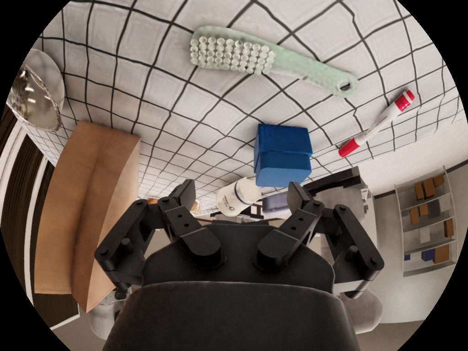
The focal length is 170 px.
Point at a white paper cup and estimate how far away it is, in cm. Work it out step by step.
Location: (232, 205)
Opposite edges: (229, 184), (246, 207)
Size in the image = sqrt((246 - 229)^2 + (207 - 184)^2) = 29 px
Real size: about 6.1 cm
Depth = focal length * real size / size in the image = 170 * 6.1 / 29 = 35.8 cm
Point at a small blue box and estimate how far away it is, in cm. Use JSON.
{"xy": [278, 165], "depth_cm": 16.7}
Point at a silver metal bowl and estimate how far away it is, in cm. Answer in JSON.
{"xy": [55, 123], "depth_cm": 11.1}
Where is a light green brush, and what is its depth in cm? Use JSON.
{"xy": [278, 60], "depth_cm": 10.8}
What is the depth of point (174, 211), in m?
0.084
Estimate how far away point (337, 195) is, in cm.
33.3
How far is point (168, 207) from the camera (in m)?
0.096
